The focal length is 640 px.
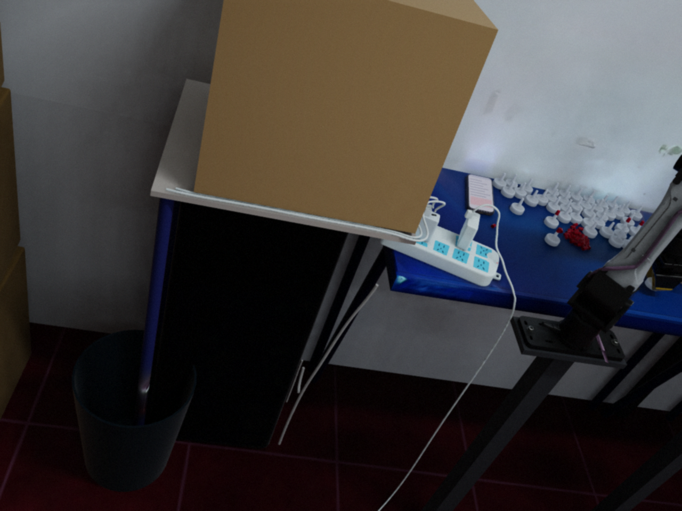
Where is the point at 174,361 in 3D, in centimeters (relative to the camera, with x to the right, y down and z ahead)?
(-37.6, 24.0, 144.7)

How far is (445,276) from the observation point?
122.6 cm

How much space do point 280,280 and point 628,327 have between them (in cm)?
72.4

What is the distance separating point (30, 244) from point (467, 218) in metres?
1.098

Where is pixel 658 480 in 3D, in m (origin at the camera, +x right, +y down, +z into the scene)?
(0.758, 0.538, 1.529)

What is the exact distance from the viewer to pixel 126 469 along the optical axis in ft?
4.748

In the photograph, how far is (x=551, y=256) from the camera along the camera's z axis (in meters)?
1.376

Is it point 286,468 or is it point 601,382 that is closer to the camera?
point 286,468

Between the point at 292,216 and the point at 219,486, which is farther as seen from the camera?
the point at 219,486

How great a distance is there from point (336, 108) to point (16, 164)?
0.885 metres

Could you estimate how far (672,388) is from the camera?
7.143ft

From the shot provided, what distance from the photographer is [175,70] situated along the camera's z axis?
1.337 metres

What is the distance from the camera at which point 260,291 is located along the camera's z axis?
4.297 ft

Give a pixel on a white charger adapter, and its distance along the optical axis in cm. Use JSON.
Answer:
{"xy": [468, 226], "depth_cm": 121.4}

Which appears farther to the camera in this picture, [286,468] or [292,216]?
[286,468]

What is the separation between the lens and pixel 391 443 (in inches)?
72.85

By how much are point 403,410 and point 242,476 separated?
542 millimetres

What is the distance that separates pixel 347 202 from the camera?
1.063 metres
